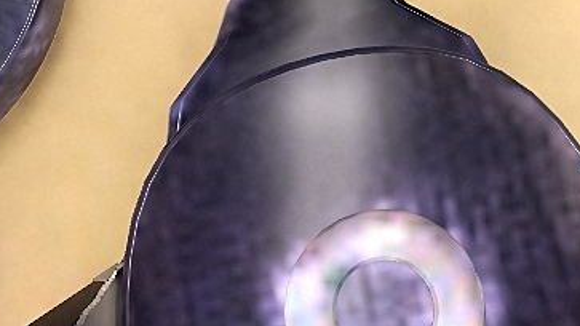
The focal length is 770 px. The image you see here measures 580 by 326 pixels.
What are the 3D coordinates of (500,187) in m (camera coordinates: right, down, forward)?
(0.028, 0.003, 0.102)

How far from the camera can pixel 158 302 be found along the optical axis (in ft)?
0.33

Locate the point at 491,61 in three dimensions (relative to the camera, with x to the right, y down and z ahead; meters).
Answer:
(0.045, -0.022, 0.169)

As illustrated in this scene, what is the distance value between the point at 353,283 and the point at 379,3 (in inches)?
1.55

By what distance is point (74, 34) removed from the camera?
0.17 metres

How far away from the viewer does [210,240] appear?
0.333 ft

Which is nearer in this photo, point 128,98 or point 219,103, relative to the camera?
point 219,103

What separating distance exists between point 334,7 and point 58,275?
3.61 inches

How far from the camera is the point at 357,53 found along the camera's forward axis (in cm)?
10.5

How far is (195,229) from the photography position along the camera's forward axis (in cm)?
10.2

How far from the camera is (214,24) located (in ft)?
0.56

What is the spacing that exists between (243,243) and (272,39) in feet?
0.10

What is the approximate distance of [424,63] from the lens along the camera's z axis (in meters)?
0.10

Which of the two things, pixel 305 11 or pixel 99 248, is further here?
pixel 99 248

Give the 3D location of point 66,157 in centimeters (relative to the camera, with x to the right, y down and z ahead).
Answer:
(-4.8, -0.1, 16.9)

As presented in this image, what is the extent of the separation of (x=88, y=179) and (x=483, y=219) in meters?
0.10

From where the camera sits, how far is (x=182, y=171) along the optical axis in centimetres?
10.3

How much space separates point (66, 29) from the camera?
0.564 ft

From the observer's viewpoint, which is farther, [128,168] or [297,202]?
[128,168]

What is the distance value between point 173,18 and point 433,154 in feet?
0.29

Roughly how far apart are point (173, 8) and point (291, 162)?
82mm
